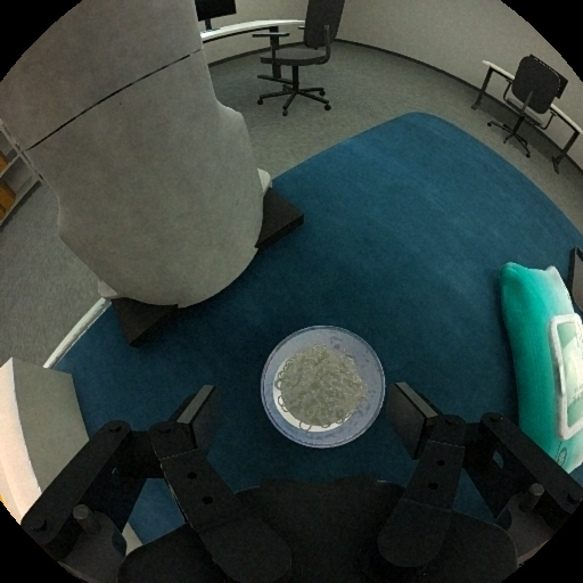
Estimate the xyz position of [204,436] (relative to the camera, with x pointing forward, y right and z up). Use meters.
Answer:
(0.084, -0.035, -0.059)

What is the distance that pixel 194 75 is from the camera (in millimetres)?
74

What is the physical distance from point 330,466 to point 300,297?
4.72 inches

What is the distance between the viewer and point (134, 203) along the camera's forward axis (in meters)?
0.094

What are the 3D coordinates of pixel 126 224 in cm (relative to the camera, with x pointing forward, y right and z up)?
(10.2, -8.3, 3.3)

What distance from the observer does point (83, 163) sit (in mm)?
65

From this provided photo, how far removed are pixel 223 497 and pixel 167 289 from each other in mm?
140

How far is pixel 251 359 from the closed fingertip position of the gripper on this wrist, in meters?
0.056

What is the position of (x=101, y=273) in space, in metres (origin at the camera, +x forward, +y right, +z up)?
(0.137, -0.133, 0.012)

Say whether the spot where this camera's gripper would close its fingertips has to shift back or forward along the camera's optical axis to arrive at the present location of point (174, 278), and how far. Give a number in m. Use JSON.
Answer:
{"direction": "forward", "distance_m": 0.027}

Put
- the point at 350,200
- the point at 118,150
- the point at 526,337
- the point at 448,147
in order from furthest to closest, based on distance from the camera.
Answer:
1. the point at 448,147
2. the point at 350,200
3. the point at 526,337
4. the point at 118,150

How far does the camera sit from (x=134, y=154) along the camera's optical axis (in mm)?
76

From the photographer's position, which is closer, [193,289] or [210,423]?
[210,423]

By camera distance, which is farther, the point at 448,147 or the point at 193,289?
the point at 448,147

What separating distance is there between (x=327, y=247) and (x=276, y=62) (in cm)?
184.5

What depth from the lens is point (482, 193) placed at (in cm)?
22.9

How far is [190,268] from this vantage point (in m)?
0.145

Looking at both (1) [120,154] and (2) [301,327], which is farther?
(2) [301,327]

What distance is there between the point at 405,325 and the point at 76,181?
215 millimetres

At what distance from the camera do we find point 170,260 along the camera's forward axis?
133 millimetres

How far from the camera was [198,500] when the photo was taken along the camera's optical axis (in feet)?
0.119

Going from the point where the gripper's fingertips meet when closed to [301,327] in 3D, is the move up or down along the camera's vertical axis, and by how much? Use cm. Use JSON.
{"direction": "up", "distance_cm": 3.0}

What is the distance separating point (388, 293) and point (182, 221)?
0.150 m

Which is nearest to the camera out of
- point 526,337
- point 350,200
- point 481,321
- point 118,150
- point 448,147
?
point 118,150

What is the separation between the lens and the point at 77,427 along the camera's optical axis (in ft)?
0.412

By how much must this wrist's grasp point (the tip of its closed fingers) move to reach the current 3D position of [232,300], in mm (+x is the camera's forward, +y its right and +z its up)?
(61, -51, 49)
